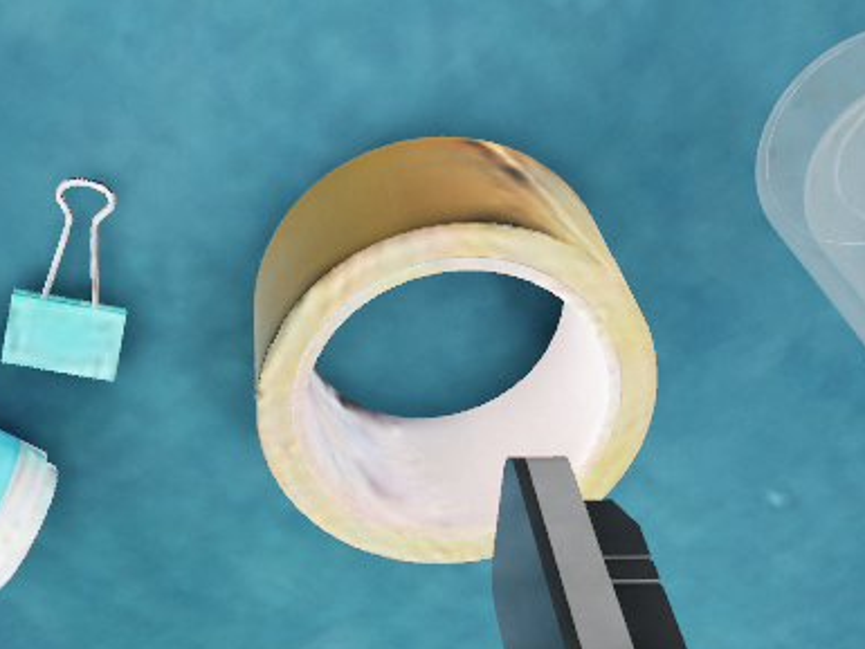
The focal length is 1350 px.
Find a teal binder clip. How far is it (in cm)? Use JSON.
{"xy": [68, 335], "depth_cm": 38.0}
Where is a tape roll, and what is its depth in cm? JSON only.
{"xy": [369, 223], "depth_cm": 32.6}
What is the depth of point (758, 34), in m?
0.345
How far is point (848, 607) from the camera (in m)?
0.453
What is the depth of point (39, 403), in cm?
40.4
